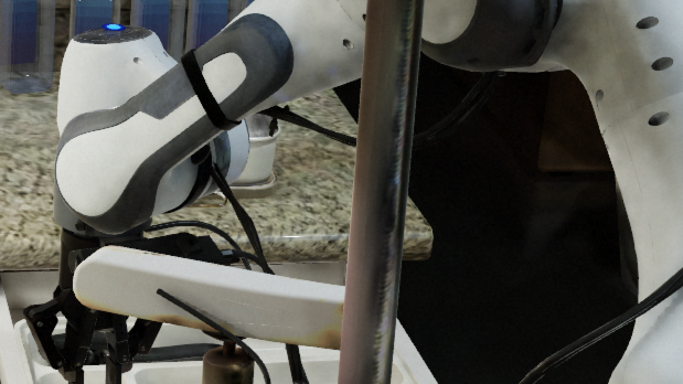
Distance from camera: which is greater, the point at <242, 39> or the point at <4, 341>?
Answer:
point at <4, 341>
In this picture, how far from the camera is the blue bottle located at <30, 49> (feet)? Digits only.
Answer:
7.6
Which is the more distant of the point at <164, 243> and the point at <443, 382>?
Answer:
point at <443, 382>
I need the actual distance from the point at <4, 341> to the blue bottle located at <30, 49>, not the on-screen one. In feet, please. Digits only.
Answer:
1.7
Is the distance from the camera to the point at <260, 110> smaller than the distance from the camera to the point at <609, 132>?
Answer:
No
